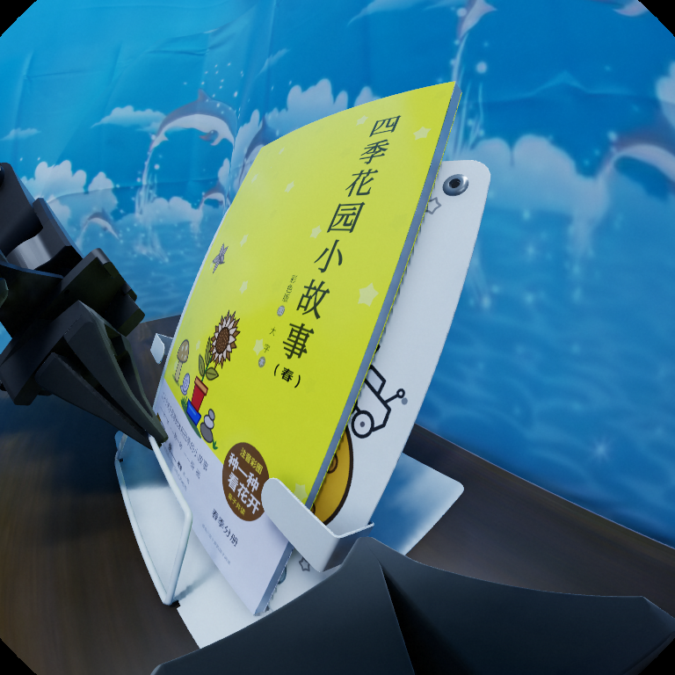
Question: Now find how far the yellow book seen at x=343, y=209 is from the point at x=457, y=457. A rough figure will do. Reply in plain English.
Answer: Straight-line distance, the point at x=457, y=457 to the yellow book seen at x=343, y=209: 17 cm.

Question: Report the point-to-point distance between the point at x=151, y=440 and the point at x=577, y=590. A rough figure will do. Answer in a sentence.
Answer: The segment joining the point at x=151, y=440 and the point at x=577, y=590 has a length of 23 cm.

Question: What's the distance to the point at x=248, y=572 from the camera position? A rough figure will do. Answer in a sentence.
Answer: The picture puts the point at x=248, y=572 at a depth of 10 cm.

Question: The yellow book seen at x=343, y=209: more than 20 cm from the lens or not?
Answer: no

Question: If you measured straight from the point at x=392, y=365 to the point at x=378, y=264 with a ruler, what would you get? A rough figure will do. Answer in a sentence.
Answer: Going straight from the point at x=392, y=365 to the point at x=378, y=264 covers 3 cm.

